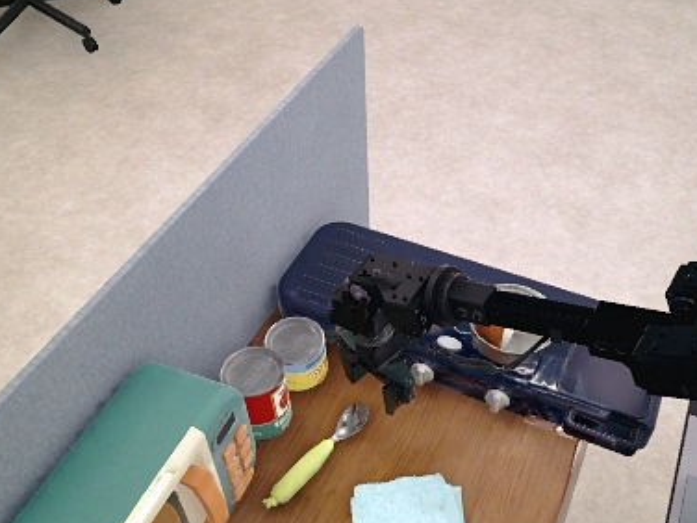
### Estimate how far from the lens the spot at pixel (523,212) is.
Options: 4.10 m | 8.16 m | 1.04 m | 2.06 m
2.06 m

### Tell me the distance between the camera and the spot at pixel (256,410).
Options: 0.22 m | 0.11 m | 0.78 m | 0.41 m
0.78 m

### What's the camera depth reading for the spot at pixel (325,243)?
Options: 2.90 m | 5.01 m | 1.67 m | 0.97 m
0.97 m

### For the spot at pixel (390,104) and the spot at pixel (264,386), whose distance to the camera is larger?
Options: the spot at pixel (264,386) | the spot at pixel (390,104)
the spot at pixel (390,104)

